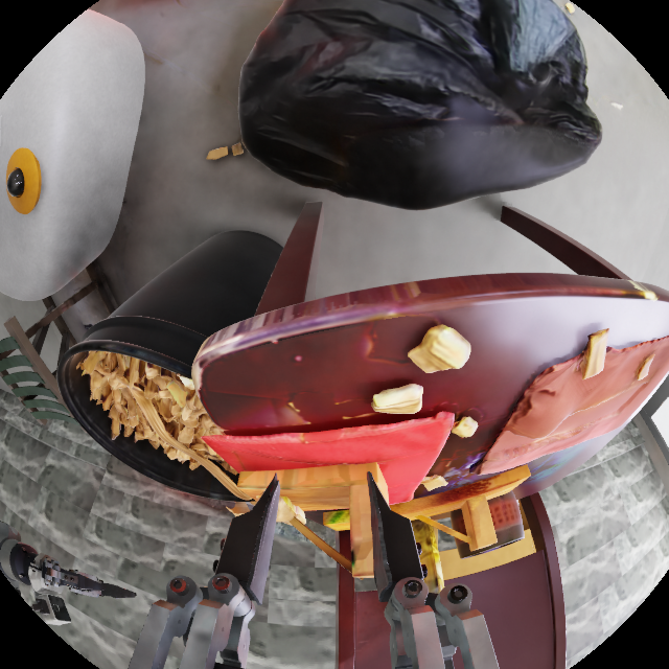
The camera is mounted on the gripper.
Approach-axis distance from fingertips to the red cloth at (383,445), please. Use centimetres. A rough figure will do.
4 cm
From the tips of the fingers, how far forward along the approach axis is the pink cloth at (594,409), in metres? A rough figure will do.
0.05 m
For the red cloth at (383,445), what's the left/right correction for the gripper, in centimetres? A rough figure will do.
3 cm right
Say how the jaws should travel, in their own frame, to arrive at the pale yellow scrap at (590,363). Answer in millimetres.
158 mm right, then 47 mm up, then 12 mm forward
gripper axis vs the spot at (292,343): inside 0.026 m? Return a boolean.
False
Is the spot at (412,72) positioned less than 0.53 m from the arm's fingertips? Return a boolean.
True
